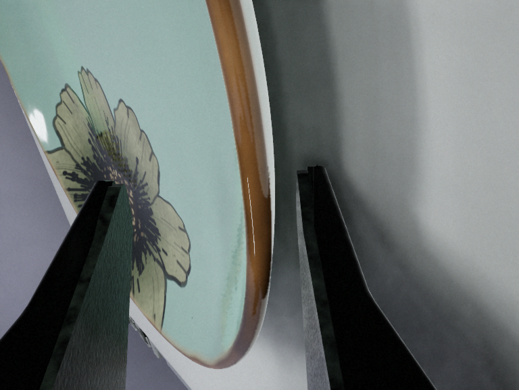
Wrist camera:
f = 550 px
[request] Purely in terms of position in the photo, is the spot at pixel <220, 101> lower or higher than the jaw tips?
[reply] In the photo, the spot at pixel <220, 101> appears higher than the jaw tips.
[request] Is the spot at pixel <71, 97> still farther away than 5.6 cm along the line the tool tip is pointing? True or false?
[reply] True.
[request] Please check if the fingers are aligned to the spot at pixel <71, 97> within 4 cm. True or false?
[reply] False.
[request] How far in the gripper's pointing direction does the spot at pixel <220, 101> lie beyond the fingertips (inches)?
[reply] The fingertips would draw level with the spot at pixel <220, 101> after a forward move of 0.7 in.
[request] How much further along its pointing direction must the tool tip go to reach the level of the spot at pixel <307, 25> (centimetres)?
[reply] The axial distance from the jaws to the spot at pixel <307, 25> is 1.2 cm.
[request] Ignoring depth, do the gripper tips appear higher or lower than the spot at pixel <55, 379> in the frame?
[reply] In the frame, the gripper tips appear higher than the spot at pixel <55, 379>.
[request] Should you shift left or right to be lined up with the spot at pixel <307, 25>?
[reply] In the photo, the spot at pixel <307, 25> is found to the right of the gripper.
